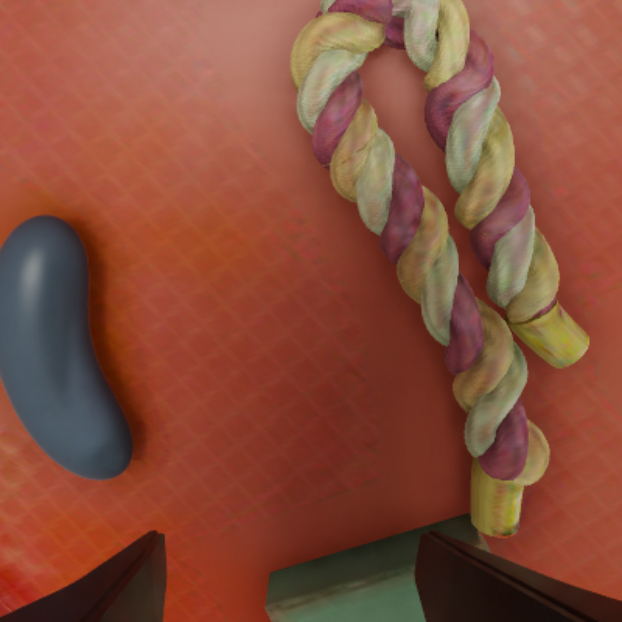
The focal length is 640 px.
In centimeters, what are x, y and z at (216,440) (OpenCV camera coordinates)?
(-2.8, 3.6, 18.8)

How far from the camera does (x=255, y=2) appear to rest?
149mm

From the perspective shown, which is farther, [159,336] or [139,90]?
[159,336]

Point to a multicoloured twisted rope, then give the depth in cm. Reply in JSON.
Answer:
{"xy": [515, 272], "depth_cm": 15.4}

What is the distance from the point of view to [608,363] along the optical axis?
0.176 meters

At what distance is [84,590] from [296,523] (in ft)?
0.407

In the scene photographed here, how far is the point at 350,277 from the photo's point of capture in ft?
0.561

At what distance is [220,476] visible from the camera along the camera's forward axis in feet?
0.627

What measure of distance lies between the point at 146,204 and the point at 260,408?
65 mm

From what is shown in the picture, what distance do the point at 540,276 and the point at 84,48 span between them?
127mm

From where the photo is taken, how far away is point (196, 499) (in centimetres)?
19.4

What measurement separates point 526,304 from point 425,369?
0.033 metres

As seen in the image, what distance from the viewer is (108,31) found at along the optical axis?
15.2 cm

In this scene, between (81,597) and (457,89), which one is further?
(457,89)

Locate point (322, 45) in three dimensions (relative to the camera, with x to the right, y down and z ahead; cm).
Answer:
(0.3, -6.1, 14.0)

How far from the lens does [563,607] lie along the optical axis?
7.6 cm

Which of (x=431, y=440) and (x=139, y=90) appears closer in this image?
(x=139, y=90)

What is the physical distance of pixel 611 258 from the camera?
167 mm
